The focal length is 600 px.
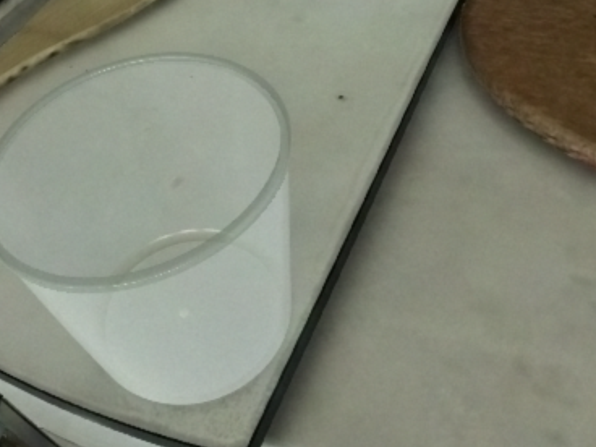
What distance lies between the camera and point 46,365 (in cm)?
16.2

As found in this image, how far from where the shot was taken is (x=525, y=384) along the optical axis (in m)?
0.16

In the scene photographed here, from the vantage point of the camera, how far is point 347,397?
159 millimetres

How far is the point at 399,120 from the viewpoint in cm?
21.7

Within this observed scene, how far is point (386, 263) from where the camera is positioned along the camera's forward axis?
18.7 cm

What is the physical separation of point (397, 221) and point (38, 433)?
401mm

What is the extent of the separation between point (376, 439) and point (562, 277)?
0.264 ft

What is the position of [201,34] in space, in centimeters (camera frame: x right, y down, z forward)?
(-4.5, -8.7, 26.6)

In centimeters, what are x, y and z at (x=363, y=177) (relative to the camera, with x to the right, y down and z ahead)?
(2.2, -1.5, 20.0)

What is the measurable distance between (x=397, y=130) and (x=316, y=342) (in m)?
0.09

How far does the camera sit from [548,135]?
0.700 feet

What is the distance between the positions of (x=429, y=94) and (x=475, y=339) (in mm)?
114

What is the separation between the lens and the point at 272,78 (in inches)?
9.40

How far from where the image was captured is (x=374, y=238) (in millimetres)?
194
